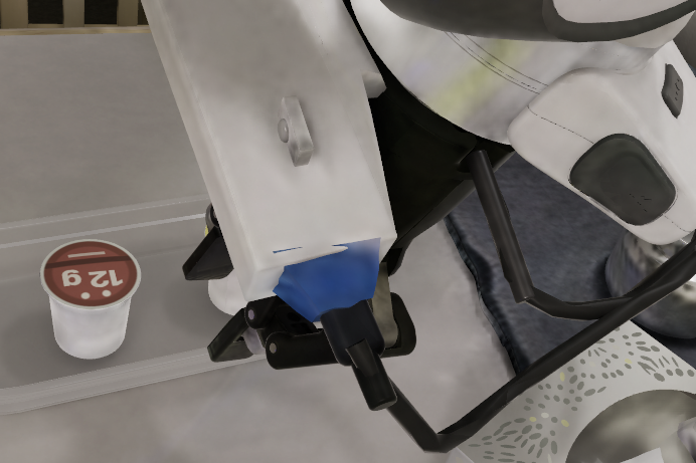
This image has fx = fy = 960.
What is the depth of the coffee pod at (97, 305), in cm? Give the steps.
Actual span ≈ 6.0 cm
Opposite edges: (81, 240), (110, 353)
Apparent span = √((110 - 81)² + (353 - 240)²) = 117 px
Distance = focal length × actual span / apparent span = 960 × 6.0 / 117 = 49.2 cm
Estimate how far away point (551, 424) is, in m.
0.346
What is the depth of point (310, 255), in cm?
22.5
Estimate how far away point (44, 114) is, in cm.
62.7
